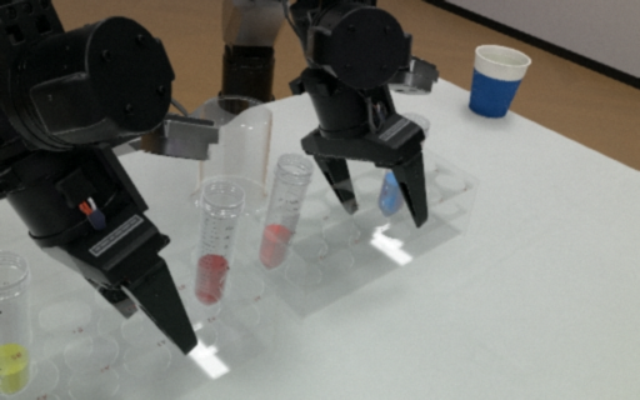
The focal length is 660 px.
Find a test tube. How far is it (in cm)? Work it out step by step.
Pixel: (218, 200)
Endpoints: (216, 268), (224, 180)
Span in pixels = sqrt((224 - 216)^2 + (268 - 180)^2) = 88 px
True span: about 6.5 cm
Distance from the camera = focal length * true span / span in pixels = 660 * 6.5 / 88 = 48.8 cm
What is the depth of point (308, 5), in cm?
52.3
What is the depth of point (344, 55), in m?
0.465
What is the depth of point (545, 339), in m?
0.574
